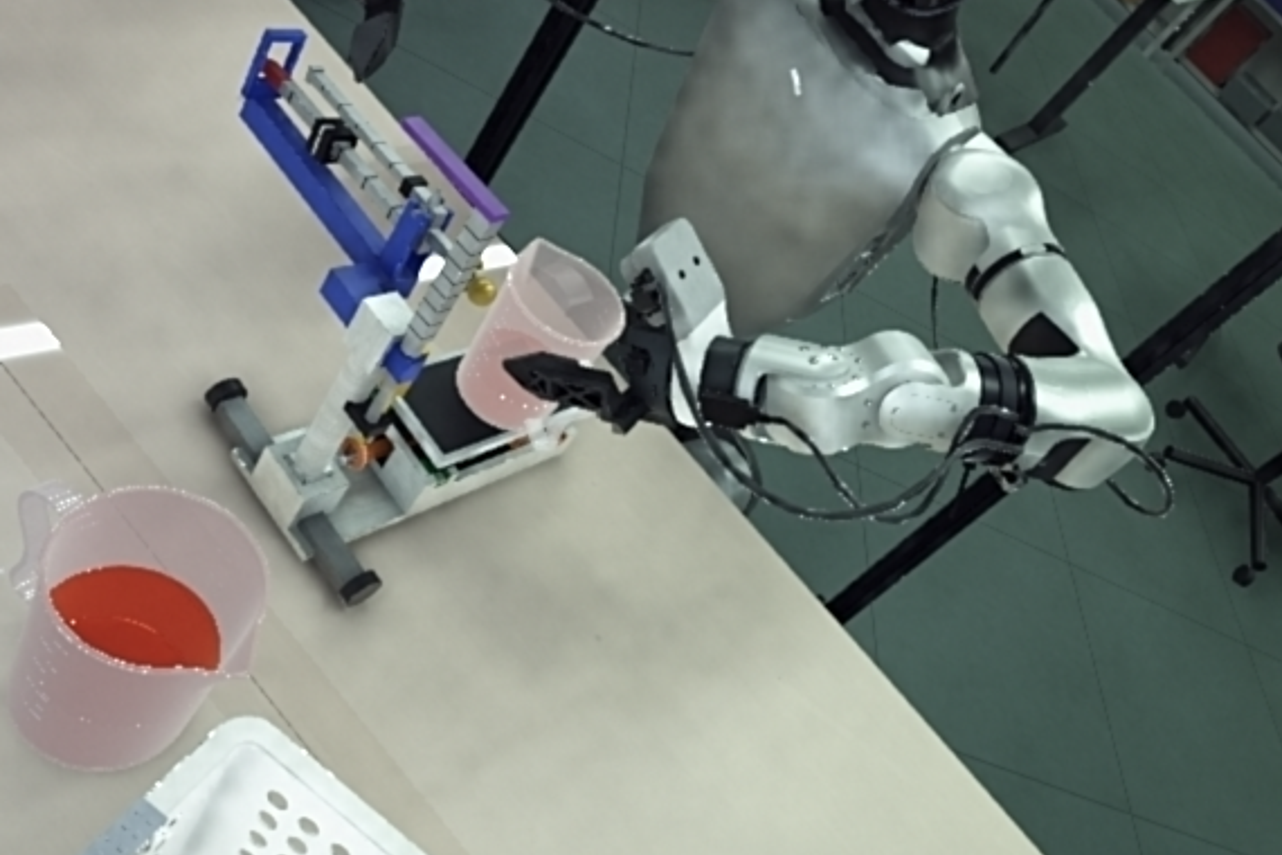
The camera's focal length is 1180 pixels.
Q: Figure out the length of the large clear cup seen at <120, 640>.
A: approx. 138 millimetres
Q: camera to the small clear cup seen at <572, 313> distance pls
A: approx. 753 millimetres
